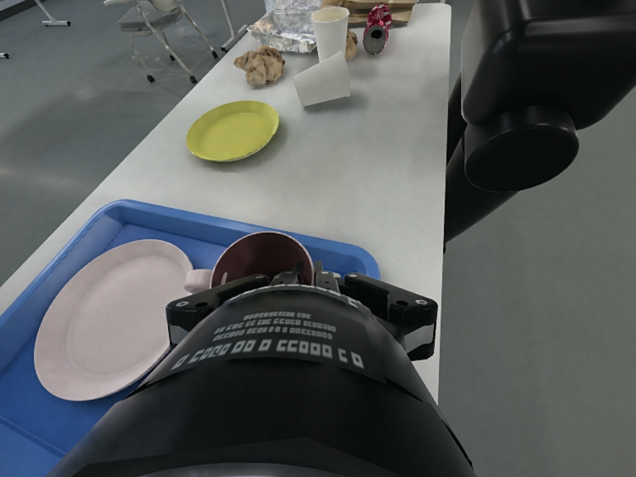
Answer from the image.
- Along the viewing direction, how far away is the pale pink plate at [108, 320], in cm?
= 28.3
- How far must I translate sideways so my jaws align with the yellow-green plate at [252, 126], in cm?
= left by 12.5
- Alignment to the pale pink plate at [108, 320], two components please: lateral and vertical. Report lengths in cm.
= left by 25.2 and down by 8.5
- Does the hand have to go higher or lower in its camera image to point at the yellow-green plate at [252, 126]?
= up
- What is the remaining forward travel for the fingers to reach the yellow-green plate at [252, 126], in cm?
= 30.3
